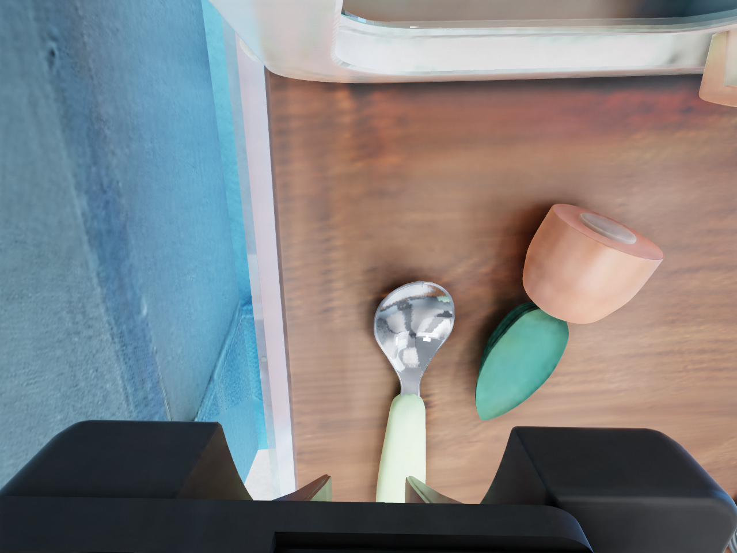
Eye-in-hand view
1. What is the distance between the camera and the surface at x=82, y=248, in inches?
Around 8.0 in
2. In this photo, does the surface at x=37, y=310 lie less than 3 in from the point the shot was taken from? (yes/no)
No
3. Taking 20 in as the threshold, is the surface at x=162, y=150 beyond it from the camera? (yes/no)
No
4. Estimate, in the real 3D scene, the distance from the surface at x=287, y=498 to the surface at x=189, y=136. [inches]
Around 11.6 in
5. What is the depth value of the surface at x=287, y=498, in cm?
Around 10.1 cm
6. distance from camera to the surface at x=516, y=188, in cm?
Around 14.8 cm
